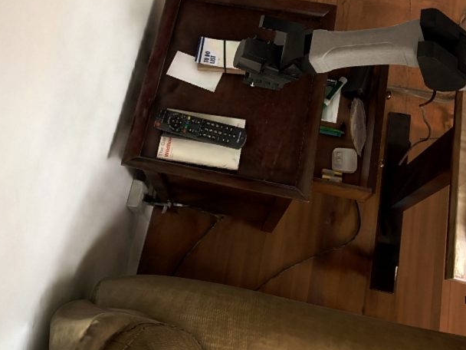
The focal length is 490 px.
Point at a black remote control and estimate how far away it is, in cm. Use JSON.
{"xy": [177, 126], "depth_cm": 111.0}
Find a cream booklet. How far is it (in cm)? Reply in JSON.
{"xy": [192, 152], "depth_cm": 113.4}
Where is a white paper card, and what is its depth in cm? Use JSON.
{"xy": [180, 70], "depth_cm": 121.1}
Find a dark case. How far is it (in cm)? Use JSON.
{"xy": [361, 76], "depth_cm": 125.9}
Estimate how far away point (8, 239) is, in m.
0.72
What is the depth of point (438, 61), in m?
0.76
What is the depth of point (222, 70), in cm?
119.1
